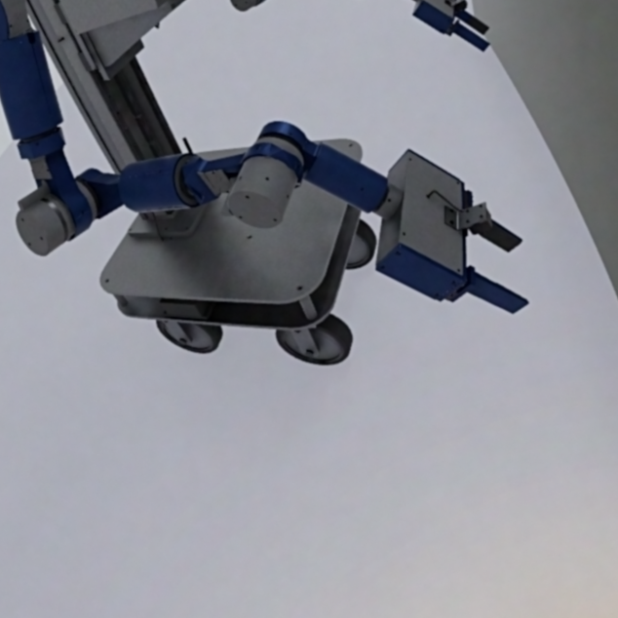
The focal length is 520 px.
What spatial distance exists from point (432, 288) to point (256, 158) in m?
0.216

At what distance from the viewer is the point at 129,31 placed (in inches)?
30.58

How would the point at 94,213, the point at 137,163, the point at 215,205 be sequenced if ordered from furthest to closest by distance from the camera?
the point at 215,205, the point at 94,213, the point at 137,163

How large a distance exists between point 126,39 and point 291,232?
0.502 metres

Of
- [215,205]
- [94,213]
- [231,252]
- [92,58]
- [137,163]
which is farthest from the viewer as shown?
[215,205]

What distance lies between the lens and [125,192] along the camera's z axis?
55.0 cm

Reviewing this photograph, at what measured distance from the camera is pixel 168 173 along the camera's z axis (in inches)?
20.23

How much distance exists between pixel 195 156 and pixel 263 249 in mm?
537

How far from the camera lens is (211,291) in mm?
1015

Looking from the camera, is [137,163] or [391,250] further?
[137,163]

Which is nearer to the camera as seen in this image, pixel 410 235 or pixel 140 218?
pixel 410 235

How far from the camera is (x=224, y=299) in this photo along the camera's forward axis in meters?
0.996

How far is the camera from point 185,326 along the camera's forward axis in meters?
1.300

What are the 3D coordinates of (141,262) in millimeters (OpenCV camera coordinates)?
(-378, -99, 1140)

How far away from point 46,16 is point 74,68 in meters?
0.126

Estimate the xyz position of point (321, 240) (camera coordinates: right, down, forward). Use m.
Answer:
(0.024, -0.135, 1.023)

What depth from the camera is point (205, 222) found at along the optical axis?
1.169m

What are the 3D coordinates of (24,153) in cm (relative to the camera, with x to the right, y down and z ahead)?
(-32.5, -16.8, 51.6)

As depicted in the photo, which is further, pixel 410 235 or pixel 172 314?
pixel 172 314

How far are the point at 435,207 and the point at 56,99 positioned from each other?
0.440m

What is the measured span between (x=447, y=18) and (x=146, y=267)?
85.4cm

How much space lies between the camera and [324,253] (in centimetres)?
99.6

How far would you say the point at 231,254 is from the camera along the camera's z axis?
1070 millimetres
